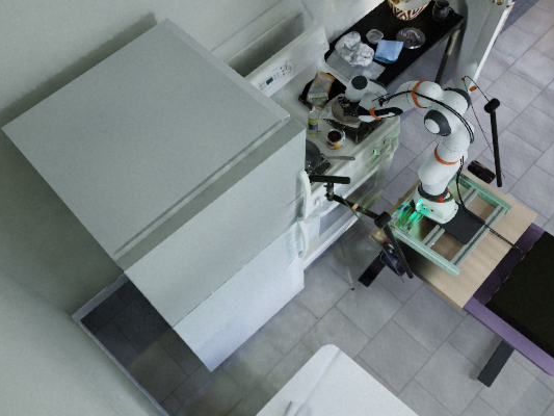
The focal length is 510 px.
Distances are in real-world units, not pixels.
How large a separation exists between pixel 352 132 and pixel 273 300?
1034 mm

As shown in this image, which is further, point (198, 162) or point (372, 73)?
point (372, 73)

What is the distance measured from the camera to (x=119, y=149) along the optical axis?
171.5 cm

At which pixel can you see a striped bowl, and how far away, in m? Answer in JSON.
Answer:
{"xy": [397, 13], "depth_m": 3.126}

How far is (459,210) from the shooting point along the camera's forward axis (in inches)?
101.24

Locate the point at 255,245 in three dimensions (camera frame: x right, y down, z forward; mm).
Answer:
(-93, 161, 2142)

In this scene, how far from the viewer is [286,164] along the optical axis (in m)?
1.809

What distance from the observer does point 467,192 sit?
2.617 metres

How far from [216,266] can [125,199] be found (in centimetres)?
51.9

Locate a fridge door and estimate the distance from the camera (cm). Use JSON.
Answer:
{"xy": [212, 316], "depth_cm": 235.9}

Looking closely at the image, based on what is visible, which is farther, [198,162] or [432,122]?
[432,122]

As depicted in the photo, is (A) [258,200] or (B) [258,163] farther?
(A) [258,200]

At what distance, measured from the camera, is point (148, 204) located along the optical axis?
1608 mm

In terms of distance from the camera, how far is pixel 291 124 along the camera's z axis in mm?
1731

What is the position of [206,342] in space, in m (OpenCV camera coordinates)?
(-0.356, 0.678, 2.541)

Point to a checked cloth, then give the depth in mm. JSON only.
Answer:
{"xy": [327, 113], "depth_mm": 2661}

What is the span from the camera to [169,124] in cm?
175.6

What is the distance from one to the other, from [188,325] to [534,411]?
2010 millimetres

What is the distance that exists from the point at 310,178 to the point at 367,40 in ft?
4.833

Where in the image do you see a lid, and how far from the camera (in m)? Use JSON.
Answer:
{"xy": [418, 36], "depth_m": 3.114}

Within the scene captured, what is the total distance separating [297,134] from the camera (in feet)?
5.610
